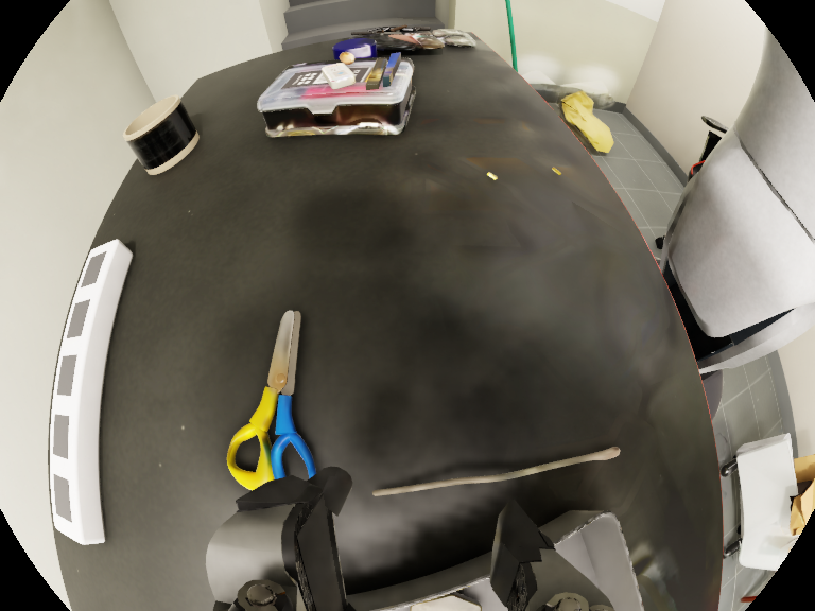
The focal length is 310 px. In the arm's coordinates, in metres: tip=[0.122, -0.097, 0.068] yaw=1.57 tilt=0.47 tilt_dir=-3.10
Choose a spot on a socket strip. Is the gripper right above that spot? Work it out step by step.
Socket strip: pixel (116, 259)
Where the gripper would land: (419, 494)
Offset right in the image ≈ -0.286 m
Offset up in the image ≈ 0.156 m
Image right, in the arm's axes = (cos(yaw), sin(yaw)) = (cos(1.57), sin(1.57)) = (0.001, 1.000)
Image up, in the arm's axes = (-sin(yaw), cos(yaw)) = (-1.000, 0.001)
Move = offset right * image right + offset up * image up = -0.286 * (0.001, 1.000) + 0.156 * (-1.000, 0.001) = (-0.156, -0.286) m
Target = tip + move = (0.122, -0.097) + (-0.156, -0.286) = (-0.034, -0.383) m
Length of the move = sqrt((-0.156)^2 + (-0.286)^2) = 0.326 m
Lined up (within 0.02 m)? 0.326 >= 0.02, so no
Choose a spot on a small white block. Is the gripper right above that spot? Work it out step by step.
Small white block: pixel (336, 73)
Where the gripper would land: (419, 494)
Offset right in the image ≈ -0.078 m
Offset up in the image ≈ 0.346 m
Image right, in the arm's axes = (cos(yaw), sin(yaw)) = (cos(1.57), sin(1.57)) = (0.001, 1.000)
Image up, in the arm's axes = (-sin(yaw), cos(yaw)) = (-1.000, 0.001)
Move = offset right * image right + offset up * image up = -0.078 * (0.001, 1.000) + 0.346 * (-1.000, 0.001) = (-0.346, -0.078) m
Target = tip + move = (0.122, -0.097) + (-0.346, -0.078) = (-0.224, -0.175) m
Length of the move = sqrt((-0.346)^2 + (-0.078)^2) = 0.355 m
Lined up (within 0.02 m)? 0.355 >= 0.02, so no
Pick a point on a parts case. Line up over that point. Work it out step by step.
Parts case: pixel (299, 101)
Where the gripper would land: (419, 494)
Offset right in the image ≈ -0.116 m
Offset up in the image ≈ 0.324 m
Image right, in the arm's axes = (cos(yaw), sin(yaw)) = (cos(1.57), sin(1.57)) = (0.001, 1.000)
Image up, in the arm's axes = (-sin(yaw), cos(yaw)) = (-1.000, 0.001)
Move = offset right * image right + offset up * image up = -0.116 * (0.001, 1.000) + 0.324 * (-1.000, 0.001) = (-0.324, -0.116) m
Target = tip + move = (0.122, -0.097) + (-0.324, -0.116) = (-0.202, -0.213) m
Length of the move = sqrt((-0.324)^2 + (-0.116)^2) = 0.344 m
Lined up to begin with (within 0.02 m)? 0.344 >= 0.02, so no
